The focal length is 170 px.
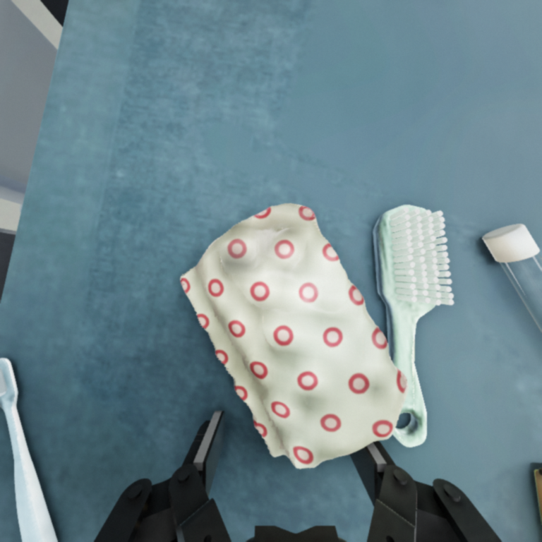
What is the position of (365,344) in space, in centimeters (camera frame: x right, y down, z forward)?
(5.1, 4.0, 9.3)

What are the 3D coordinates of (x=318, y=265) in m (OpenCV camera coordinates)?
(0.026, -0.003, 0.096)

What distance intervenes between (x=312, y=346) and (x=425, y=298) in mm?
78

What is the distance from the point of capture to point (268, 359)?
9.7cm

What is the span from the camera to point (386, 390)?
3.58 inches

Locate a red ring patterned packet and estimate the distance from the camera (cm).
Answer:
(279,291), 9.4 cm

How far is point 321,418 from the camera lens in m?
0.094

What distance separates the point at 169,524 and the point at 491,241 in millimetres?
240

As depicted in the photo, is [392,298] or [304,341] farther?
[392,298]

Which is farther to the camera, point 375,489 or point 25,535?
point 25,535

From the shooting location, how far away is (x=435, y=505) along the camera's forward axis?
7.5 cm

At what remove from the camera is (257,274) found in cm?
9.4

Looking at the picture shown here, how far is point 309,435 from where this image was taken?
0.315 feet

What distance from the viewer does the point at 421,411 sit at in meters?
0.117

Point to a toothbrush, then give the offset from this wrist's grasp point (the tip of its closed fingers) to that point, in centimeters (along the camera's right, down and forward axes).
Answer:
(35,508), offset (-17.0, 5.1, -1.4)

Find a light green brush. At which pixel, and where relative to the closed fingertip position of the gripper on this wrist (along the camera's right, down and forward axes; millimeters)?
(394, 266), offset (76, -114, -12)

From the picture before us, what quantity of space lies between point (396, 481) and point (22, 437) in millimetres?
241

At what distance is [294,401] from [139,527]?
0.079 metres

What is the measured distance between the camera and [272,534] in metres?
0.065

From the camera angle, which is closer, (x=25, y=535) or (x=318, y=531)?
(x=318, y=531)
